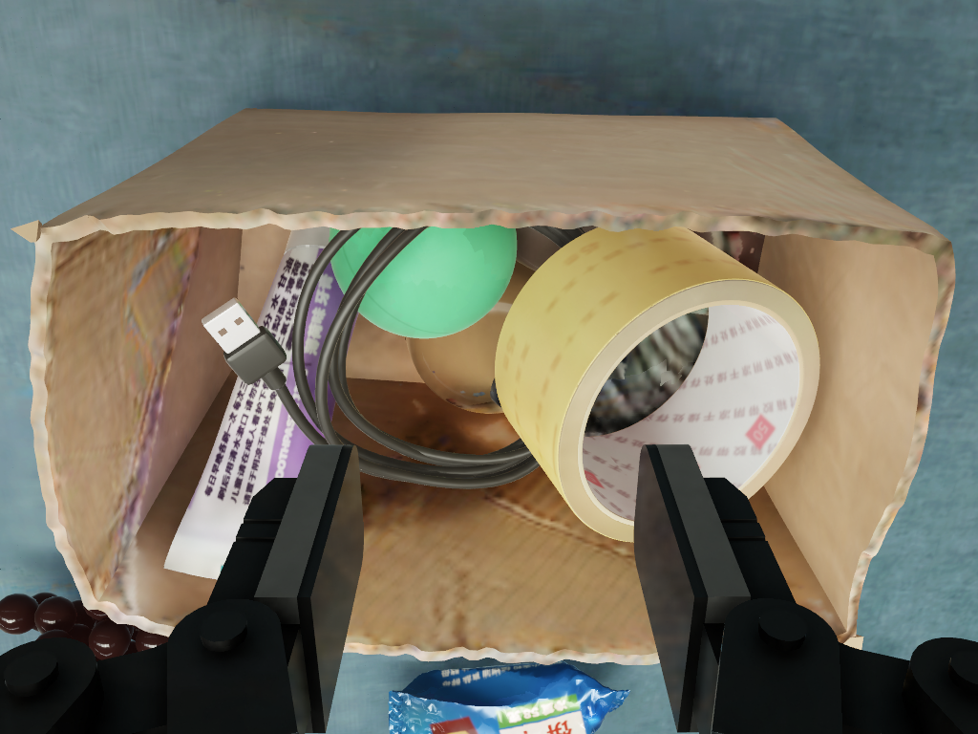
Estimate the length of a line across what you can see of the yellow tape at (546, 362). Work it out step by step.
Physical span ≈ 10.2 cm
Opposite edges: (569, 242), (749, 497)
Span in the image = √((749 - 569)² + (497 - 242)²) = 312 px
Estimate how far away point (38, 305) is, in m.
0.231
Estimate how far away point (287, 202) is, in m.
0.229
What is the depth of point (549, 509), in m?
0.343
